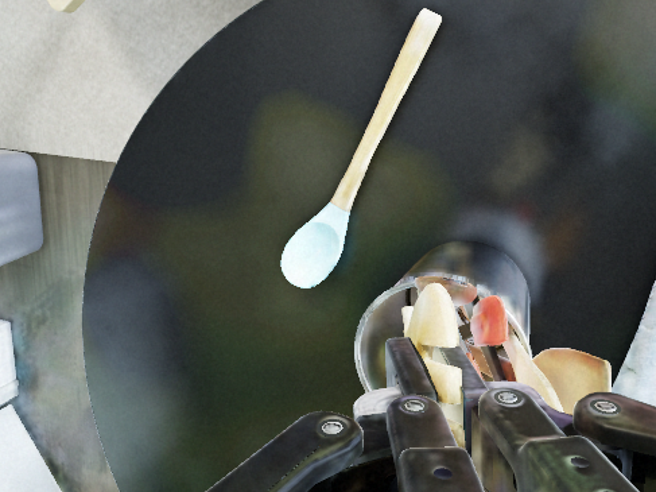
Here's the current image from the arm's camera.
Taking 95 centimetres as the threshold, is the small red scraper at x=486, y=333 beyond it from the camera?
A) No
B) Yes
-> A
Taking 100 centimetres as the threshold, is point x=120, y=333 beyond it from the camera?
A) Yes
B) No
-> B
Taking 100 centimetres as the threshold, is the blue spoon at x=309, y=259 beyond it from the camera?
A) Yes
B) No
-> B
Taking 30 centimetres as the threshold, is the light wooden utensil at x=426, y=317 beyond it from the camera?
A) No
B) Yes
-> A
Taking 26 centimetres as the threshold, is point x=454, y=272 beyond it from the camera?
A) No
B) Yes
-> B
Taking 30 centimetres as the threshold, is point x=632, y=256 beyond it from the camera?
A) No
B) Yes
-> B
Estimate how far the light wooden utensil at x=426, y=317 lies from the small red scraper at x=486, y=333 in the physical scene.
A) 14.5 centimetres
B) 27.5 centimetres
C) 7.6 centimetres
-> B
